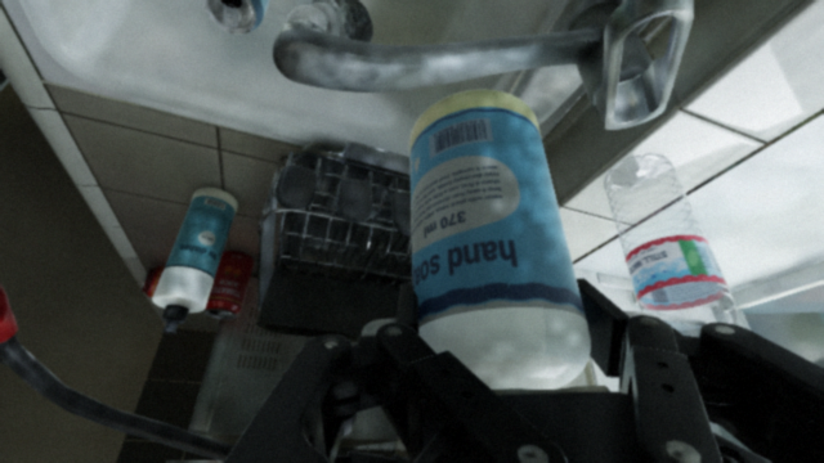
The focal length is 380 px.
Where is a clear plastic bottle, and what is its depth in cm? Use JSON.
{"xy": [674, 278], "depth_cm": 29.3}
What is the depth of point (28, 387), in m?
0.989
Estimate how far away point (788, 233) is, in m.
0.471
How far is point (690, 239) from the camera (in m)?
0.304
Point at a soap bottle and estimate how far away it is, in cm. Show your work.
Location: (205, 223)
Endpoints: (178, 304), (215, 187)
Span in pixels = √((215 − 178)² + (304 − 187)²) = 123 px
Real span ≈ 17.6 cm
Depth = focal length × real span / span in pixels = 380 × 17.6 / 123 = 54.4 cm
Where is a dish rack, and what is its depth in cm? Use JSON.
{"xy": [298, 197], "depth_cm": 37.3}
